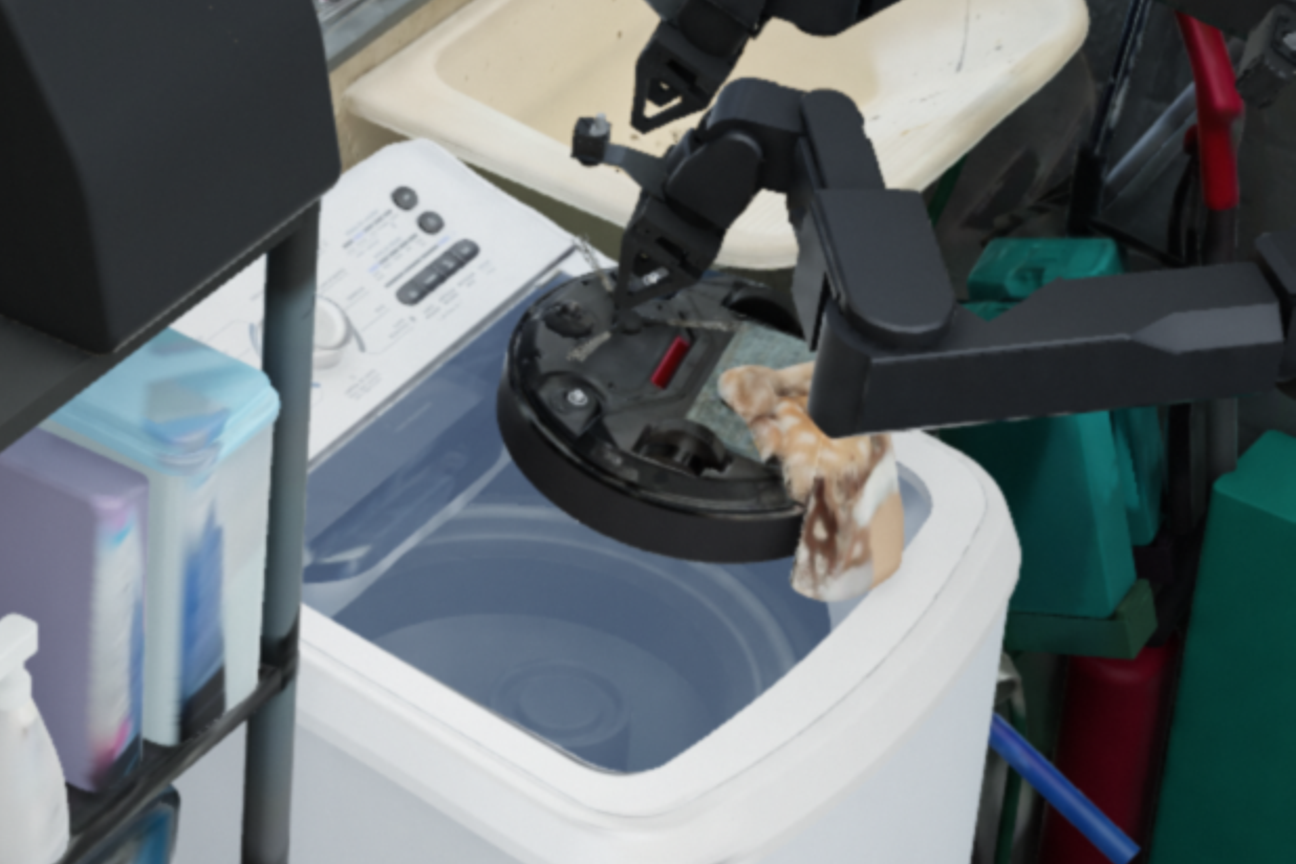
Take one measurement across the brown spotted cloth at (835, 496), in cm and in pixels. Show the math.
Physical size ≈ 18.4 cm
Endpoints: (786, 368), (870, 589)
Apparent size = √((870 - 786)² + (589 - 368)²) = 236 px
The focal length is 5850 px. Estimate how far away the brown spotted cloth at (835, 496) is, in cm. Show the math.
Distance = focal length × physical size / apparent size = 5850 × 18.4 / 236 = 456.1 cm
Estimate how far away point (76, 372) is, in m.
3.799
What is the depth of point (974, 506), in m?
4.575
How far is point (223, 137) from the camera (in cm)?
383.9
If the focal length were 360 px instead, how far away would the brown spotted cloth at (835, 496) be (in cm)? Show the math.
Distance = focal length × physical size / apparent size = 360 × 18.4 / 236 = 28.1 cm
